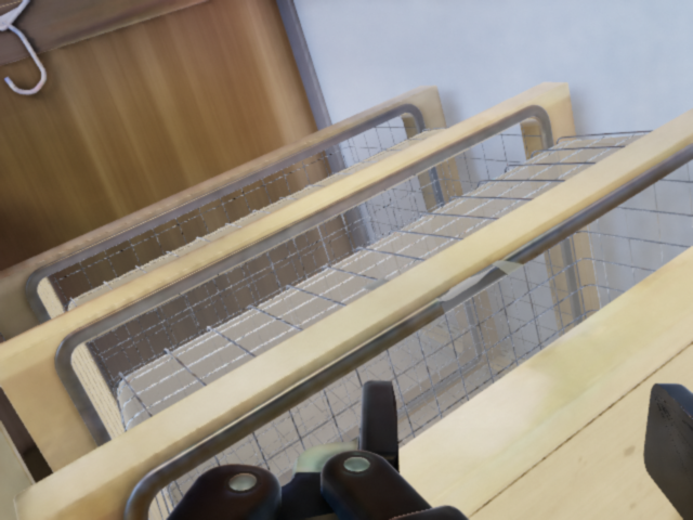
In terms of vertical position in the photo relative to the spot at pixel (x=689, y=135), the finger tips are further down.
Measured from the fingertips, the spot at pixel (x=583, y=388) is 0.121 m away.
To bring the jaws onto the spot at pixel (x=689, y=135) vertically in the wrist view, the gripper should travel 0.055 m up.
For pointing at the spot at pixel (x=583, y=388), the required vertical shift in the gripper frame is down.
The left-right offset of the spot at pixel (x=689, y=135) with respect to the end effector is 0.190 m right.
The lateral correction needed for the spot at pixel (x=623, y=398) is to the right.
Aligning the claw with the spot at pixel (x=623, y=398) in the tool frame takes 0.072 m right and 0.046 m down.
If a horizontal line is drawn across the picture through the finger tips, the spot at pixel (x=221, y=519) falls below it.
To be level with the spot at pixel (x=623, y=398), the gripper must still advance 0.116 m.
